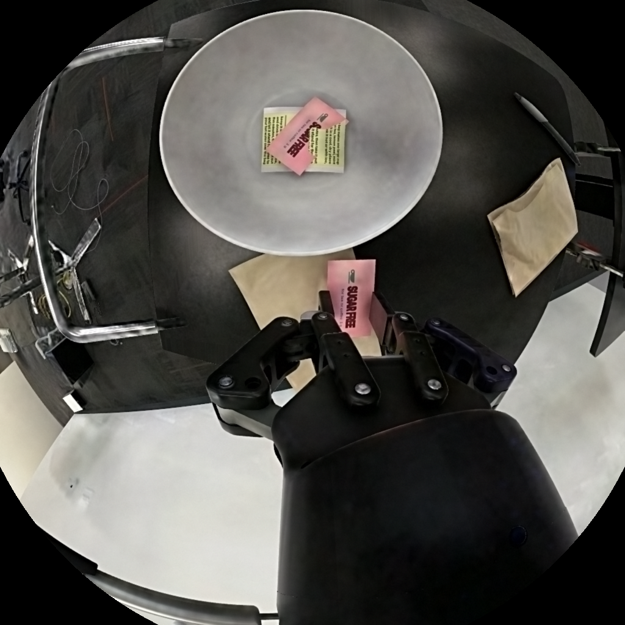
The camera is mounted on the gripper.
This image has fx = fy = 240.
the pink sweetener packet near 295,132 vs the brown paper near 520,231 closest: The pink sweetener packet
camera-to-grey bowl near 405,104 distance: 11.2 cm
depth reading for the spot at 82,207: 96.3 cm
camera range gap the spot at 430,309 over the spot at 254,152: 7.1 cm
